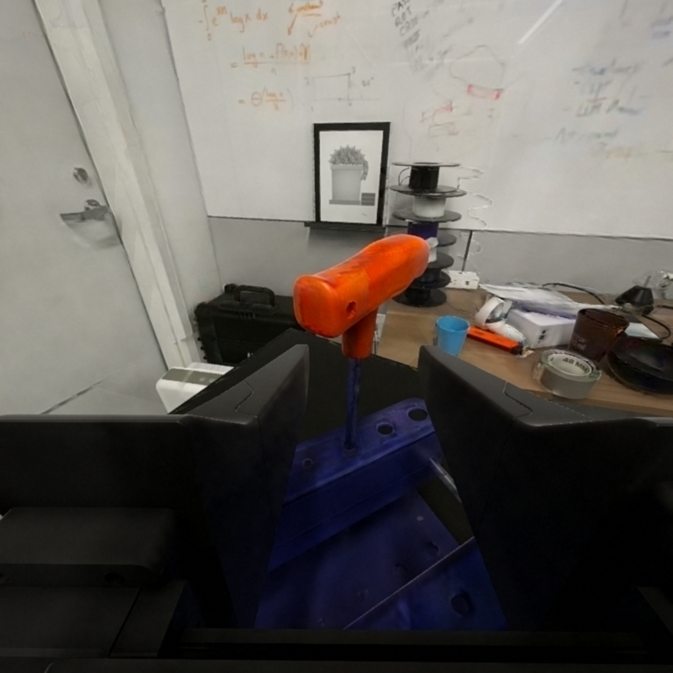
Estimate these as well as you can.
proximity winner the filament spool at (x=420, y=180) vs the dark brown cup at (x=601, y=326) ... the dark brown cup
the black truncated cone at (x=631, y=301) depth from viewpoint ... 0.956 m
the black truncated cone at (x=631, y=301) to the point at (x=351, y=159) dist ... 1.009 m
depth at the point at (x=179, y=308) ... 1.244 m
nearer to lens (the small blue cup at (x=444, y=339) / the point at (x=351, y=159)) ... the small blue cup at (x=444, y=339)
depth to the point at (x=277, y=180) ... 1.200 m
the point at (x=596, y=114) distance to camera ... 0.888 m
